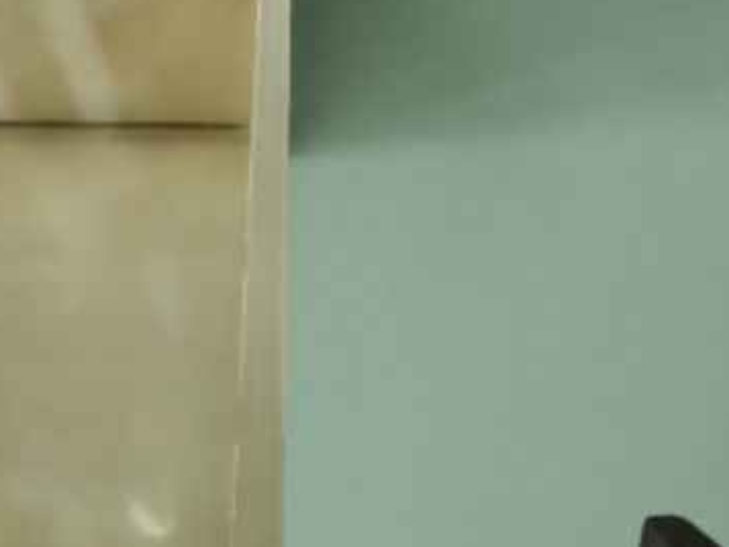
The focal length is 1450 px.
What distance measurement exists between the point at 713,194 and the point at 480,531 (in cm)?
13.3

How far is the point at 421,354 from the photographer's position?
390 mm

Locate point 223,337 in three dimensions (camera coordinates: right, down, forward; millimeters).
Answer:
(-27, 12, 279)

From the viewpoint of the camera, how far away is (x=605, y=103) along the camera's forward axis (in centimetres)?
34.3

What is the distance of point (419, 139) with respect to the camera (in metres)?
0.35

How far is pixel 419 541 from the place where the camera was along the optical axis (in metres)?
0.44

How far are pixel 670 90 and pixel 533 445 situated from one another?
0.391 ft

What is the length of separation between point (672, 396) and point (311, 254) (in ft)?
0.37

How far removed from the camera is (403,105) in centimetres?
34.1

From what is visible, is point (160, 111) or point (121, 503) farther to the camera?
point (160, 111)

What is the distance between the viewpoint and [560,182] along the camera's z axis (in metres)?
0.36

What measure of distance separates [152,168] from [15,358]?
68 millimetres

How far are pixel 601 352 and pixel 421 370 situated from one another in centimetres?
4.9

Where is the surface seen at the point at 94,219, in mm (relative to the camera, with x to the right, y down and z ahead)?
(-58, -12, 308)

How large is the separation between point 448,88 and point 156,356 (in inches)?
4.15

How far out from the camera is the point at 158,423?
0.26 metres

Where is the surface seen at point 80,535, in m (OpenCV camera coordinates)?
(-0.047, 0.044, 0.237)

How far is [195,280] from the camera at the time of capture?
0.959 feet

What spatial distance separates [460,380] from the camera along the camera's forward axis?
397 mm
